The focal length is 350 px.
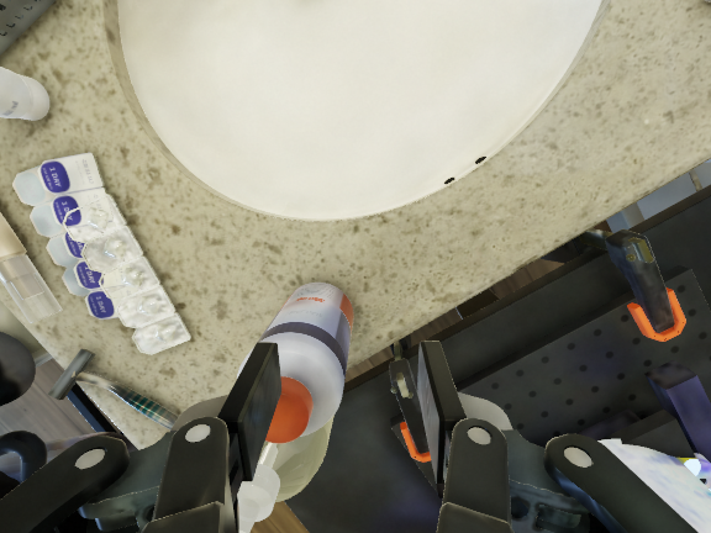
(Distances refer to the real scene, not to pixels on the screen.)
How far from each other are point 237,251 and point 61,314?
18.9 centimetres

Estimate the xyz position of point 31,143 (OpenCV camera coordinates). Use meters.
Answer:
(-0.279, -0.107, 0.318)

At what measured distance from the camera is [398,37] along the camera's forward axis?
1.331ft

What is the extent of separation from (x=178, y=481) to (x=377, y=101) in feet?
1.388

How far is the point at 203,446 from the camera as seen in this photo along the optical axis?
3.02 inches

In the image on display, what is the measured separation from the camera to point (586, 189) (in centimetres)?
29.4

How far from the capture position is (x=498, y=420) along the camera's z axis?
0.292ft

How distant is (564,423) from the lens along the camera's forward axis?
32.8 centimetres

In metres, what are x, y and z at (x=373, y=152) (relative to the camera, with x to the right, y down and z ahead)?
(0.022, -0.132, 0.408)

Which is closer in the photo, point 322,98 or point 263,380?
point 263,380

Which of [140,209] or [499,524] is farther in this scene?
[140,209]

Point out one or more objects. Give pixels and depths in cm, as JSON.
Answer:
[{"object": "blister pack strip", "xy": [148, 312], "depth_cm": 33.6}]

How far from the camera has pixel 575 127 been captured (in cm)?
28.3

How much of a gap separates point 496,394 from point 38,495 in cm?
33.0

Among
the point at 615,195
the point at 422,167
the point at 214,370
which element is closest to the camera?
the point at 615,195

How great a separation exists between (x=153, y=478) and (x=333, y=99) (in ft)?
1.389

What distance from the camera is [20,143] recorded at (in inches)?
12.53

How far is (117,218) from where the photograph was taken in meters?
0.321
